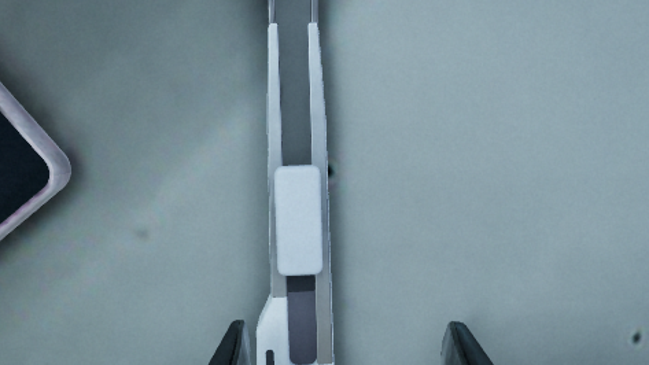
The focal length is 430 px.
For alignment with pixel x=497, y=207, is a left correction of the hand required? (Y/N)
Answer: N.
Is the fingertip distance to pixel x=100, y=2 shorter than 0.2 m? (Y/N)
Answer: Y.
In this wrist-cam shot, is pixel x=87, y=334 on the left or the right side of the fingers? Tell me briefly.
Answer: My answer: left.
Robot, how far forward along the approach axis is pixel x=87, y=334 from your fingertips (m)? Tell me briefly.
Answer: Approximately 0.019 m.
How far must I push the gripper forward so the fingertips line up with pixel x=497, y=207 (m)? Tell me briefly.
Answer: I'd say 0.045 m.
